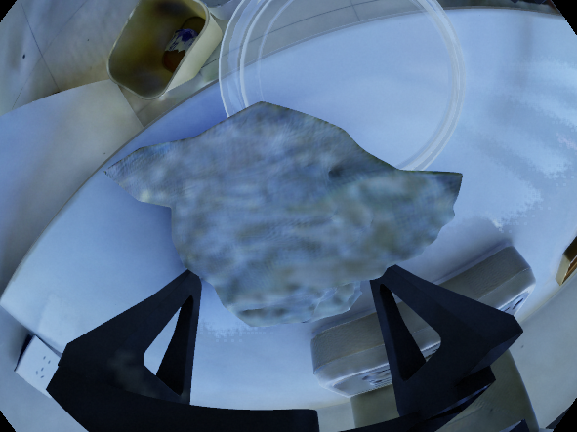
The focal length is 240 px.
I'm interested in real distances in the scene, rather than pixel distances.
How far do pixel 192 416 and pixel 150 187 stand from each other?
0.205 feet

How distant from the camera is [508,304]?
0.10 meters

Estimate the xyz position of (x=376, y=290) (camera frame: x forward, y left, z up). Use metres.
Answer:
(0.108, -0.043, -0.036)

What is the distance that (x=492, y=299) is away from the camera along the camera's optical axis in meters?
0.11

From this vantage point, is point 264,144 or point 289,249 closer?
point 264,144

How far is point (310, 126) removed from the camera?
0.151 feet

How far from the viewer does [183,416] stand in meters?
0.03

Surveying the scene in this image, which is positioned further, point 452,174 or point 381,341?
point 381,341

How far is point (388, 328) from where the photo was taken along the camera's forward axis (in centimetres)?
9.3

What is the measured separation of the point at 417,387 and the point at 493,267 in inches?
4.48

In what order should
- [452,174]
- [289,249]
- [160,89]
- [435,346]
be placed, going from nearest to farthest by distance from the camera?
[452,174] → [289,249] → [435,346] → [160,89]

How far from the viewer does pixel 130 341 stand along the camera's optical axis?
51 mm

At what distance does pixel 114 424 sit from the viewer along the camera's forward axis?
0.03m

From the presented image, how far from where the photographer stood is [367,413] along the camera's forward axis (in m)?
0.17

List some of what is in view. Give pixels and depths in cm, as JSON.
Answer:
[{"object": "yellow waste bin", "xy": [151, 68], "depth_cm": 58.5}, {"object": "large crumpled sheet", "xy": [309, 213], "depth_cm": 5.5}]

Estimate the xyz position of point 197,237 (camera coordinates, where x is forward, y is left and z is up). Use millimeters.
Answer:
(86, 35, -8)

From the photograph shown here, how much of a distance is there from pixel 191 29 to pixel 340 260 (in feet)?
2.89

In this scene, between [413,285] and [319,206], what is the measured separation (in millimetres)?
53
